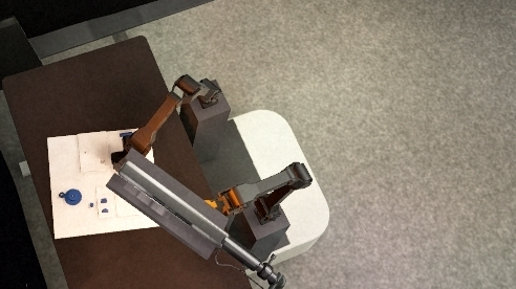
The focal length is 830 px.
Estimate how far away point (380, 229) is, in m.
3.927
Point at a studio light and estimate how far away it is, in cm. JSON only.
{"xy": [171, 195], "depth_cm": 236.8}
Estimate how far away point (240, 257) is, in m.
2.385
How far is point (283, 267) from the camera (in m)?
3.808
